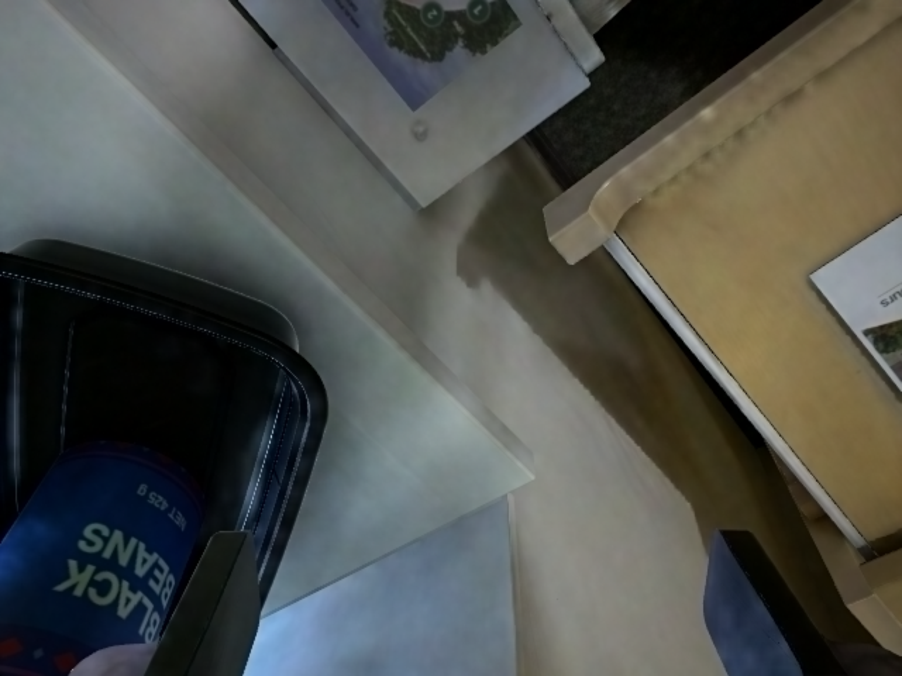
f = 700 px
[request] How far do the fingertips need to slide left or right to match up with the drawer at <742, 206>? Use cm. Roughly is fine. Answer in JSON. Positive means right.
[reply] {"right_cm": 13}
[request] how far left or right do the fingers have to go to be in line with the point at <835, 476>
Use cm. Roughly is fine. Answer in JSON. Positive means right.
[reply] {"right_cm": 23}
[request] Given the wrist camera frame, should the end effector be moved up or down to point directly at the drawer at <742, 206>? Answer in JSON.
[reply] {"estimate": "up"}
